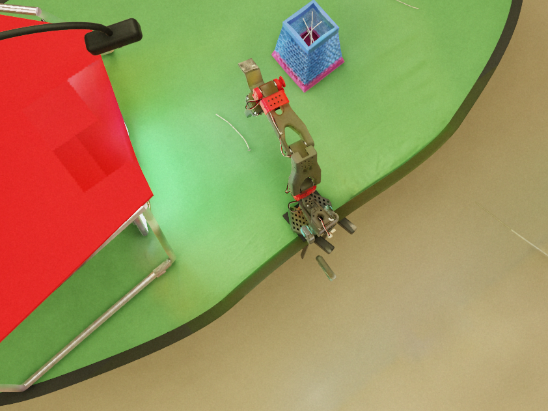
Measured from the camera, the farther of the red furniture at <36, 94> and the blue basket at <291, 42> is the blue basket.
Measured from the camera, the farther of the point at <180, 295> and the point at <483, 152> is the point at <483, 152>.
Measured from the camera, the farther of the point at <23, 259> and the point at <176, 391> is the point at <176, 391>.
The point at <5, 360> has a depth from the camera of 161 centimetres.
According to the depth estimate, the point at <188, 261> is 167 centimetres from the camera.
